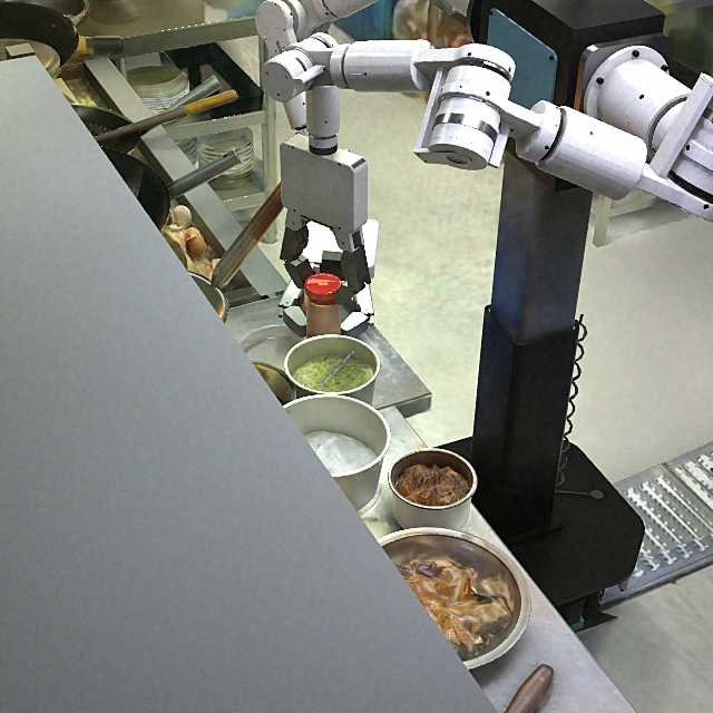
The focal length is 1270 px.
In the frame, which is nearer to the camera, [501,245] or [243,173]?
[501,245]

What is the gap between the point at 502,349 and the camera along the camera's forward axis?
2424 millimetres

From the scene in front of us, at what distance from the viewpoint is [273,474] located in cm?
94.5

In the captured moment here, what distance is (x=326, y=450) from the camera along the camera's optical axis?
2051 millimetres

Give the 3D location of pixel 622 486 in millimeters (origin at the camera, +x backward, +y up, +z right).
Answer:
(-3200, -327, 669)

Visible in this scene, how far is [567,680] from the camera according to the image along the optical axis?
1736 millimetres

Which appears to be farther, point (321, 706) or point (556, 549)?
point (556, 549)

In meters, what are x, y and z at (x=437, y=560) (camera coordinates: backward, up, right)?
(-1.889, -0.304, 0.120)

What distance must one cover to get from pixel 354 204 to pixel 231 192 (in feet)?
6.431

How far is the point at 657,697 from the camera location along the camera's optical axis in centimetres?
268.4

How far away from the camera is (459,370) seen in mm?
3577

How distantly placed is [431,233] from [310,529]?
330.7 cm

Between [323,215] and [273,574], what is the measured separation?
4.288ft

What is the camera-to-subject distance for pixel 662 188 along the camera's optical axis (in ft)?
5.847

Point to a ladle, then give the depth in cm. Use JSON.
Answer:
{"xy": [205, 106], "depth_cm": 287.6}

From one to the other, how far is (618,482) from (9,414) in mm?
2421

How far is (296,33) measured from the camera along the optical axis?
2.558 metres

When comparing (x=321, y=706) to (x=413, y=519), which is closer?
(x=321, y=706)
